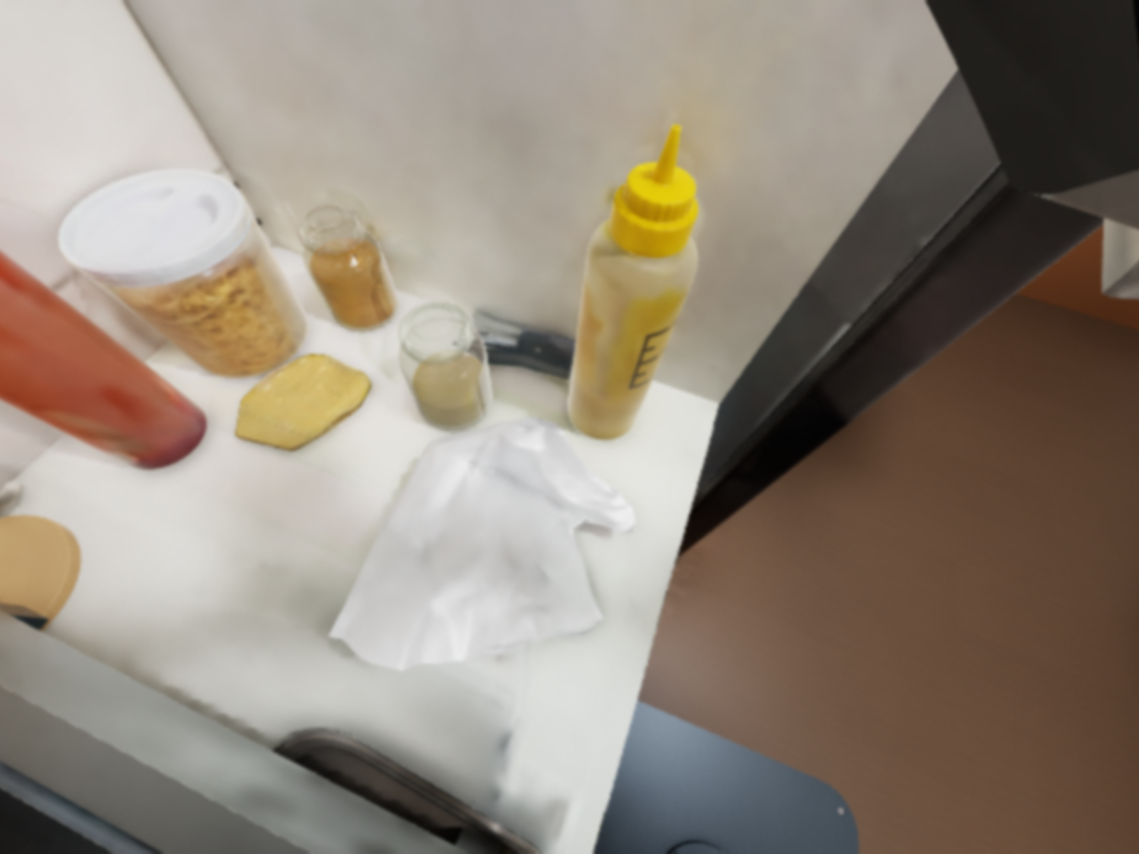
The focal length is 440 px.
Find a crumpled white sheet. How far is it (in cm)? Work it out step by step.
Pixel: (447, 580)
Edge pixels: (449, 661), (560, 428)
Apparent size = √((560 − 449)² + (661 − 428)²) = 258 px
Actual size ≈ 19.6 cm
Depth = focal length × actual size / apparent size = 440 × 19.6 / 258 = 33.4 cm
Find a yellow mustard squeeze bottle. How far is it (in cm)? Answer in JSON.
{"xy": [634, 303], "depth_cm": 30.2}
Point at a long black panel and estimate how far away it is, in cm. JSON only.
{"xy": [867, 362], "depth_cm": 43.8}
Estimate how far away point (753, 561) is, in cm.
133.0
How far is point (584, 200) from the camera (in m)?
0.364
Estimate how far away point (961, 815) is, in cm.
106.3
